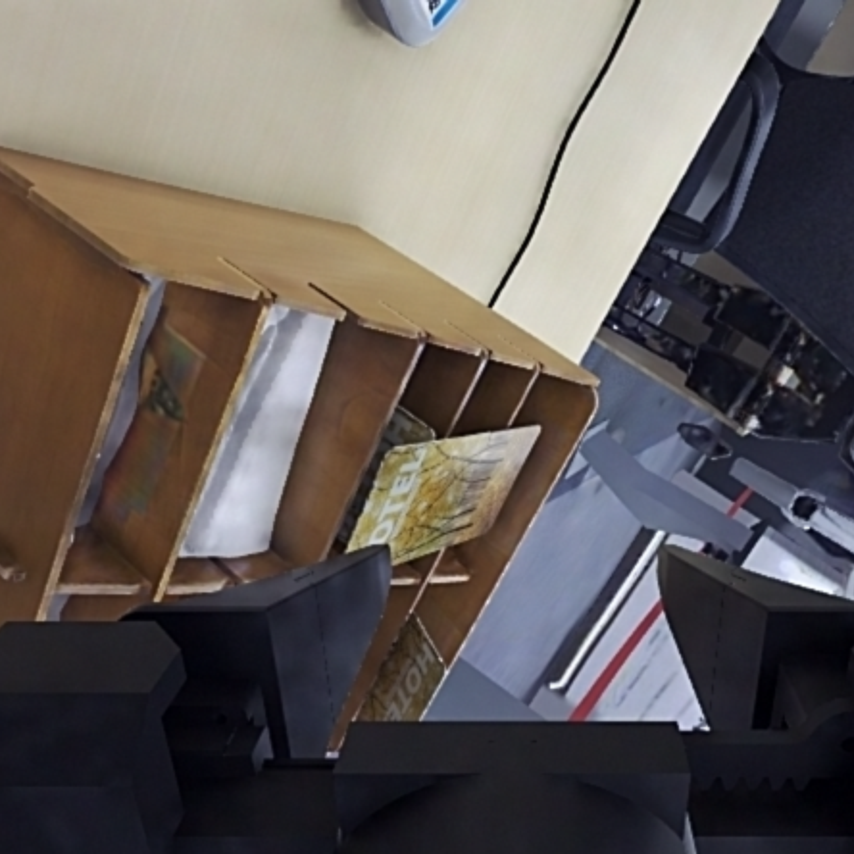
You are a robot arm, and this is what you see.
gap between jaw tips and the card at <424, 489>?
about 2.2 inches
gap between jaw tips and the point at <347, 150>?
about 7.3 inches
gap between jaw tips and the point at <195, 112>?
about 6.7 inches
